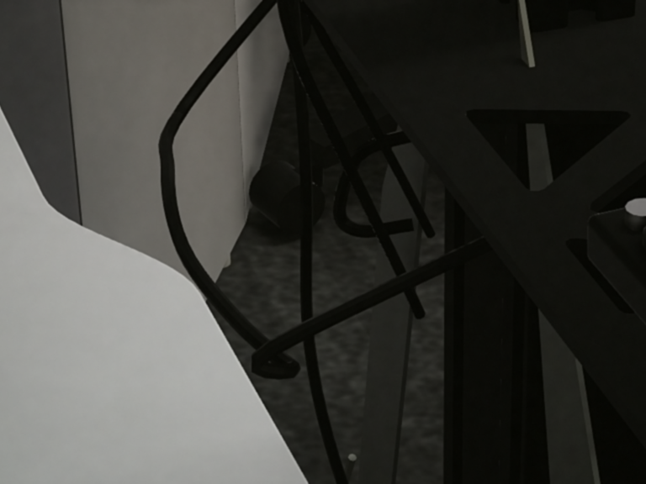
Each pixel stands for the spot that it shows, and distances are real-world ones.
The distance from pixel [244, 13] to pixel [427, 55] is 45.3 inches.
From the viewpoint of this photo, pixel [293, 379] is 67.6 inches away.
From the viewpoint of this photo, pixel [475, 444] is 33.7 inches away.
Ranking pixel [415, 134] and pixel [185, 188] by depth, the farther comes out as pixel [185, 188].
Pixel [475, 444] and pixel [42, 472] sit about 16.6 inches from each other.
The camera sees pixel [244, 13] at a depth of 73.3 inches.
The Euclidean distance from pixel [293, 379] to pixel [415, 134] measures 41.5 inches.
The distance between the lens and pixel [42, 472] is 17.8 inches.
